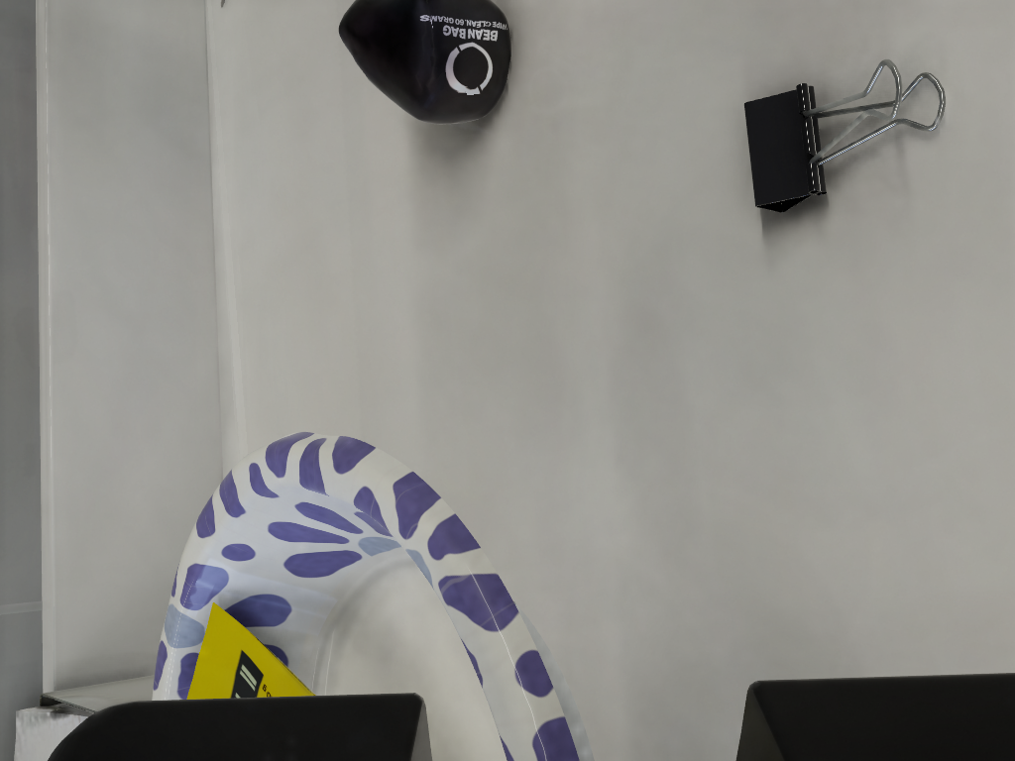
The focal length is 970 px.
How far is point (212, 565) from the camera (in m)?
0.22
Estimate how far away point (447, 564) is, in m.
0.15
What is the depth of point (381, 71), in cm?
39.3
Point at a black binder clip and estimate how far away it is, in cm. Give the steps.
Position in the image: (775, 160)
Edge pixels: (750, 162), (945, 96)
Size in the image = sqrt((945 - 750)**2 + (162 - 96)**2) = 206 px
Physical size ~ 5.5 cm
Depth = focal length * physical size / size in the image = 970 * 5.5 / 206 = 25.9 cm
